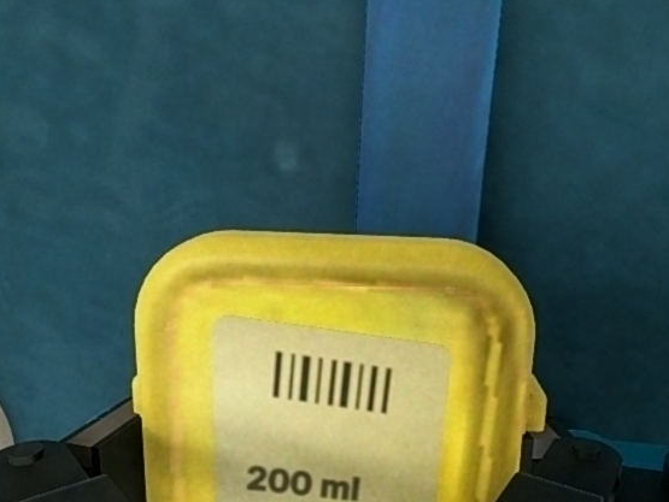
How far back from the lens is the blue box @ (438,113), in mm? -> 248
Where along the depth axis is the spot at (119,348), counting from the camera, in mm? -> 332
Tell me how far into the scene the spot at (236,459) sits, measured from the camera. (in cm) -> 11.7
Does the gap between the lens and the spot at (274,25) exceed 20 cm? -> yes
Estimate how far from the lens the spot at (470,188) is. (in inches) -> 9.9
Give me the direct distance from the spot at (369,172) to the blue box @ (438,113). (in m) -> 0.036
